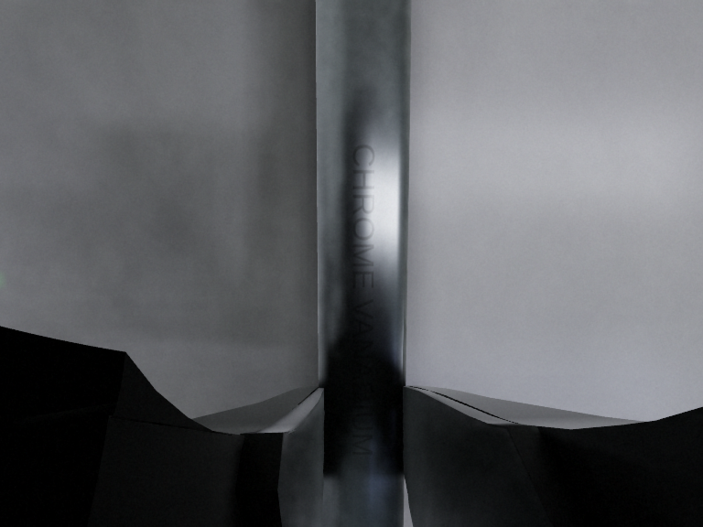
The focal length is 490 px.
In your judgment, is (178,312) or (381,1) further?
(178,312)

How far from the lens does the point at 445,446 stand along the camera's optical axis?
0.06 m

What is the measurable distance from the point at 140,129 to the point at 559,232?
4.22 inches

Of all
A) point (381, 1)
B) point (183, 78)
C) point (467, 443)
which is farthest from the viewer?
point (183, 78)

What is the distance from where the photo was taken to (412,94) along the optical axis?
0.12 m

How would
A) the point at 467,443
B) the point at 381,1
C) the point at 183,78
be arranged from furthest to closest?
the point at 183,78, the point at 381,1, the point at 467,443

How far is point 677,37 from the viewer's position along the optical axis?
0.396ft

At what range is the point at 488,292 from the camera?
0.13m

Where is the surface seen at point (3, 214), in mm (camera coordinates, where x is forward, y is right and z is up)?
(120, -86, 12)

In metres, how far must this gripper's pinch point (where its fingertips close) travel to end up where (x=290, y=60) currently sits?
0.07

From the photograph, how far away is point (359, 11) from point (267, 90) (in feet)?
0.12

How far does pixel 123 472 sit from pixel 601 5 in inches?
5.49

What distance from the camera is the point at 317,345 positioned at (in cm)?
13.0

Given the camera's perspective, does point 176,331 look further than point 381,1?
Yes

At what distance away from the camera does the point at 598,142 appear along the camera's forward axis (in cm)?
12.4

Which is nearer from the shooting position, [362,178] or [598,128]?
[362,178]

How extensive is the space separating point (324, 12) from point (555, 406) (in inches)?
4.48

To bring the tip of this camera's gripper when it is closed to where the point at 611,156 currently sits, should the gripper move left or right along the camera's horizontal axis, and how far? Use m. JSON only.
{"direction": "right", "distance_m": 0.062}

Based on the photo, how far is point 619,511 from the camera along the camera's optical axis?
0.03 meters

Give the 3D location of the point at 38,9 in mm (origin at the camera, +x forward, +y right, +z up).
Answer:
(112, -72, 59)

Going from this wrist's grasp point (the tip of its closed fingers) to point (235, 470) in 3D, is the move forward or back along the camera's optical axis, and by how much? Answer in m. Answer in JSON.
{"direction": "back", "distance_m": 0.068}

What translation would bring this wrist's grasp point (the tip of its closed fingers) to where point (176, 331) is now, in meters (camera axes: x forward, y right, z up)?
(0.027, -0.048, 0.005)

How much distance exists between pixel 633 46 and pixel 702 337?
0.08 meters

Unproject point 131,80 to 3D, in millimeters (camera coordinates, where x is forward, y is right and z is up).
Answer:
(116, -52, 43)

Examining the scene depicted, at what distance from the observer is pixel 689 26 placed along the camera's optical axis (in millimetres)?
121

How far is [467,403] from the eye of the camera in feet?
0.20
